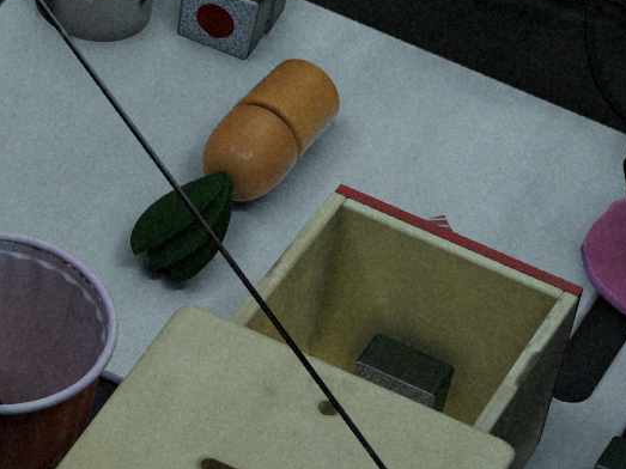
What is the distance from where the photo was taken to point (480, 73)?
1.912 metres

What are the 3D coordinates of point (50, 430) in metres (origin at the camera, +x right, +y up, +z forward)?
(-0.104, -0.077, 1.589)

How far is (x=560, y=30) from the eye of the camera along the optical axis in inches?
76.86

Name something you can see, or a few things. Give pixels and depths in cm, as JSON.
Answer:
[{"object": "orange toy carrot", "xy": [250, 166], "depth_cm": 179.7}, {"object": "toy sushi", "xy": [220, 23], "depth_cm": 188.5}]

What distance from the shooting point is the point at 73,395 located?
1.574m

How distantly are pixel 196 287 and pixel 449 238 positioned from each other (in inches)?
5.61

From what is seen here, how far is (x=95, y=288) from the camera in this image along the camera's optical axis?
1617mm

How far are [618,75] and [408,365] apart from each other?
28.4cm

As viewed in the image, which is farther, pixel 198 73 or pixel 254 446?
pixel 198 73

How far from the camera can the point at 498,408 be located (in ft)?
5.299

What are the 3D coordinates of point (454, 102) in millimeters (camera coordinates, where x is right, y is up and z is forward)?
(66, 62, 1894)

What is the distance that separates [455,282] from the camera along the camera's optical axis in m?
1.693

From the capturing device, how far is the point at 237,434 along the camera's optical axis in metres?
1.570

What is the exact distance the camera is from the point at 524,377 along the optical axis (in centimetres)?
163.2

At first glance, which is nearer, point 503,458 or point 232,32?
point 503,458

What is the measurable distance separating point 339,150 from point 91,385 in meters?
0.297

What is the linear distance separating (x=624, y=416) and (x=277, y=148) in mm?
198
